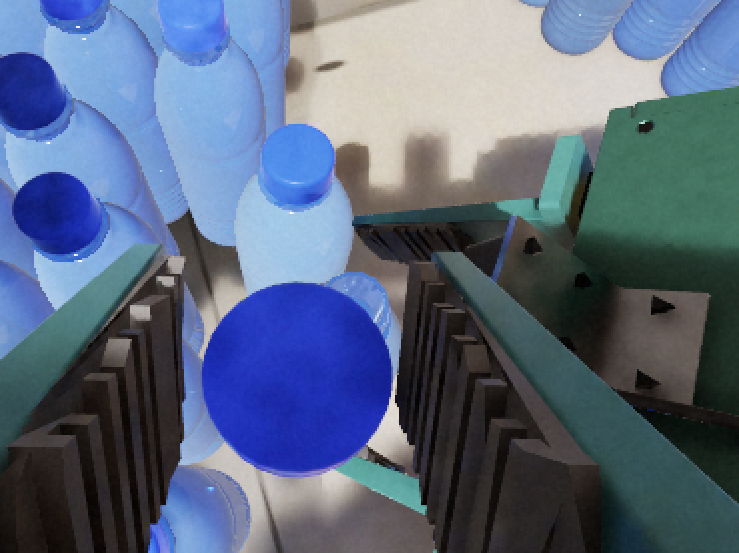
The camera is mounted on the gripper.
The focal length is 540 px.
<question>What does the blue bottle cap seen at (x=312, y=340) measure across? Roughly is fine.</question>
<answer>It measures about 3 centimetres.</answer>
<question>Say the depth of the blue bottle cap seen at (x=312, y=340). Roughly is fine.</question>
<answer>8 centimetres or so.</answer>
